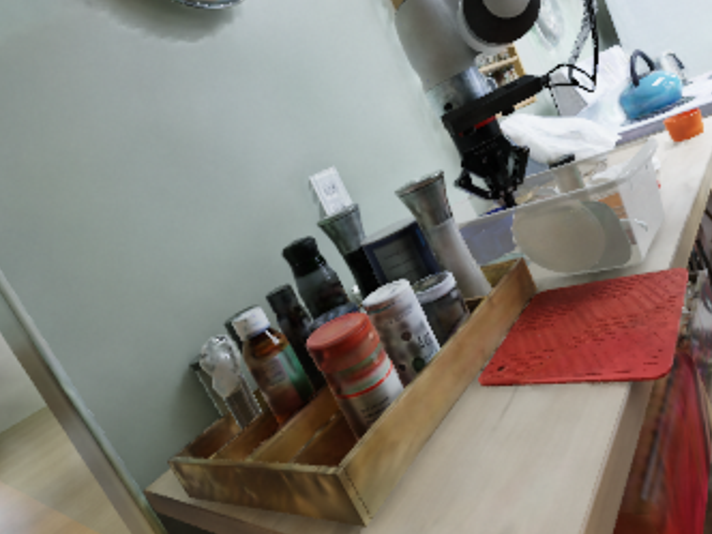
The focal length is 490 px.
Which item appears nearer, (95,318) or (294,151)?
(95,318)

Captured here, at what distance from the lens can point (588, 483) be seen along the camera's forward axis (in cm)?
30.5

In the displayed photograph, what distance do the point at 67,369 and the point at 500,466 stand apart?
0.511 metres

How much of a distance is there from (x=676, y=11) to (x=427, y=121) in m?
1.562

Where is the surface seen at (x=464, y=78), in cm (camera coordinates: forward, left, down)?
(64.7, -15.8, -26.8)

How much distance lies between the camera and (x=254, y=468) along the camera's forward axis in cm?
45.4

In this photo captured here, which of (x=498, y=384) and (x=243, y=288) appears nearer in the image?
(x=498, y=384)

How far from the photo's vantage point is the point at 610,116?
64.54 inches

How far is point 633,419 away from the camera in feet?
1.162

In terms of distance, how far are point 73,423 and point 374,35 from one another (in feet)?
2.957

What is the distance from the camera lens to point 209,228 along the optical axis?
2.492 ft

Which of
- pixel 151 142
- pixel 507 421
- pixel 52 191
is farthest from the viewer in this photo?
pixel 151 142

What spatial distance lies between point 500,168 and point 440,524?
1.652 ft

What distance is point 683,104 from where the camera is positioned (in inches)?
50.34

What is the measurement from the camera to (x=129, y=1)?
73.4 centimetres

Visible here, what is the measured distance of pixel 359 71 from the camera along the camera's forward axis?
3.334 feet

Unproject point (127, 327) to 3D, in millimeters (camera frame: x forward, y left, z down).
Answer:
(677, 276, 69)
